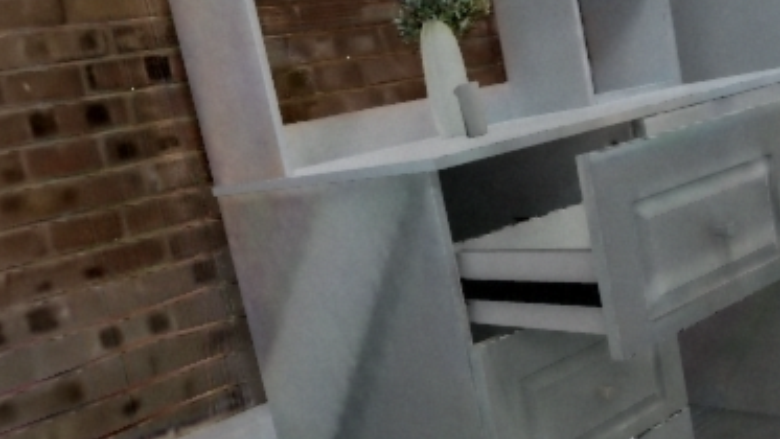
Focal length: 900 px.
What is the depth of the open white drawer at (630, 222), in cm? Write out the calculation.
Real span ≈ 22.3 cm
Edges: (609, 146), (663, 340)
Span in the image = √((663 - 609)² + (340 - 146)²) = 201 px
Distance from the camera = focal length · real span / span in the image = 900 · 22.3 / 201 = 99.9 cm
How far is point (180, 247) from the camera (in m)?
1.57
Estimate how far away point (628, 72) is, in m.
2.05
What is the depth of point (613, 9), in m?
2.03
